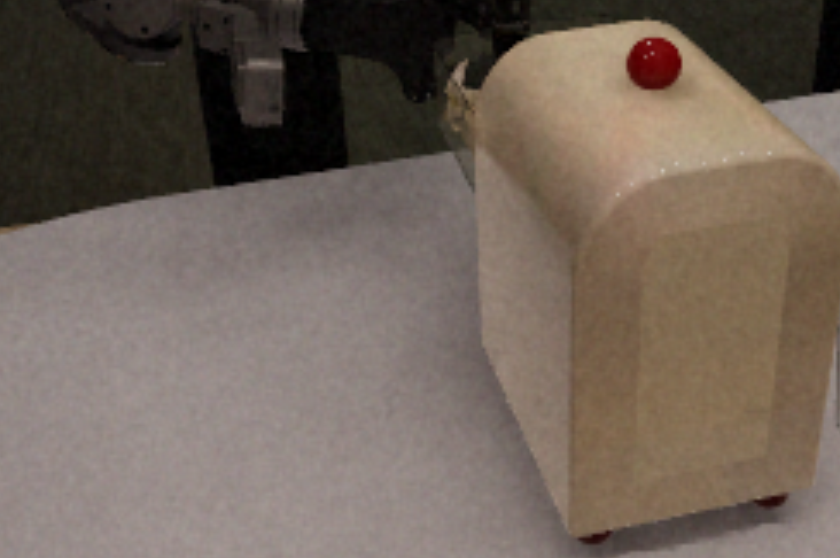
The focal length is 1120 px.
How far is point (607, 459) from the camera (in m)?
0.507
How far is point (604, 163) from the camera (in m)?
0.461
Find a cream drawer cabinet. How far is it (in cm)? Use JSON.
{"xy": [624, 346], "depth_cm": 47.8}
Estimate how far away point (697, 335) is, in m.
0.484
